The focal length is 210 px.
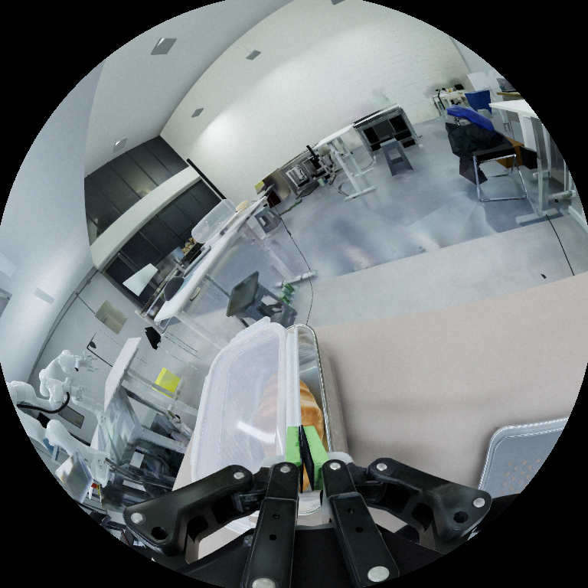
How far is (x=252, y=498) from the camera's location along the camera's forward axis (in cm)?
5.6

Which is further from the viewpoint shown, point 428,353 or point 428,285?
point 428,285

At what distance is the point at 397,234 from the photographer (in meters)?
1.593

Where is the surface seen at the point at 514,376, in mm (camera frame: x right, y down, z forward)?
(186, 69, 94)

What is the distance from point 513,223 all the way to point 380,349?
1.715m

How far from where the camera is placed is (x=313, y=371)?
0.781 feet

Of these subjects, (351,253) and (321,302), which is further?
(351,253)

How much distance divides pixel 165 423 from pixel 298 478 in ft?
6.683

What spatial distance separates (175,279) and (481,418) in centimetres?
151.1

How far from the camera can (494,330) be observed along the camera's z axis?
12.9cm

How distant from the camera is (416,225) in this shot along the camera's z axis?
151.2cm

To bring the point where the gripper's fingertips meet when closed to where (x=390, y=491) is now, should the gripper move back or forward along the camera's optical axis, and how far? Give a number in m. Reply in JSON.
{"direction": "back", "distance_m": 0.049}

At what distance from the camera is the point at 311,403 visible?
18.6cm

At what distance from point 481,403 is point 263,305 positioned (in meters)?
1.792

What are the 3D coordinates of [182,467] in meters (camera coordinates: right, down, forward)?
(-0.193, 0.301, 0.234)

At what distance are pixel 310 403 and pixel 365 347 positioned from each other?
87 millimetres

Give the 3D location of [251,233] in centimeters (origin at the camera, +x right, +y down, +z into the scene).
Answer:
(-36.8, -52.8, 172.7)

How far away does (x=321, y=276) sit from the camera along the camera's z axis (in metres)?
1.892

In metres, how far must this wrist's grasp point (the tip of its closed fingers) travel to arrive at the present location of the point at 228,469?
0.059

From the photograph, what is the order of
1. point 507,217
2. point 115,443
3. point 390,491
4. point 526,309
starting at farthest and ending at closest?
point 507,217
point 115,443
point 526,309
point 390,491

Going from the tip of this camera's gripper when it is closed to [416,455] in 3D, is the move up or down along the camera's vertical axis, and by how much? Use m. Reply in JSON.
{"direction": "down", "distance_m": 0.039}

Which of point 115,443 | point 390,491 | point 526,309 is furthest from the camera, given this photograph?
point 115,443

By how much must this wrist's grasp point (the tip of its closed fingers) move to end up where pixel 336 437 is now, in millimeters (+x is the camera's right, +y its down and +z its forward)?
(31, 24, 29)

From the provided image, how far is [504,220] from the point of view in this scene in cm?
90.2

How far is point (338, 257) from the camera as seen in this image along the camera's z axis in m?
1.926

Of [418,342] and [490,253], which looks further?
[490,253]

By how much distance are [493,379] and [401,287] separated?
4.156 feet
